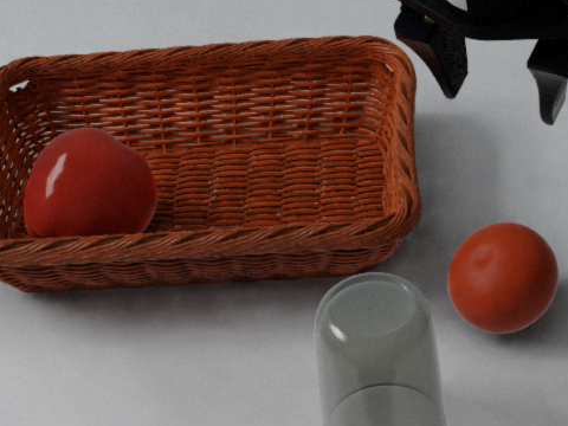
Tell me how much more distant the surface at (x=320, y=131) is than the orange round fruit at pixel (x=495, y=283). In cm, please.
Answer: That's about 17.3 cm.
Estimate the camera's range to the grey translucent cup at pixel (x=387, y=348). In cm, please.
Answer: Around 69.2 cm.
Estimate the true distance between the surface at (x=152, y=318) and the basket at pixel (x=256, y=260). In cm, please.
Answer: It comes to 8.0 cm.
Give me the range from the camera to the surface at (x=457, y=290). In cm, please.
Answer: Looks like 80.2 cm.
What is the Euclidean distance between the grey translucent cup at pixel (x=387, y=348) and the orange round fruit at pixel (x=495, y=283)? In cm, please.
Answer: It's about 11.8 cm.
So is the surface at (x=148, y=333) further from the camera than 100 cm, would you say?
Answer: nope
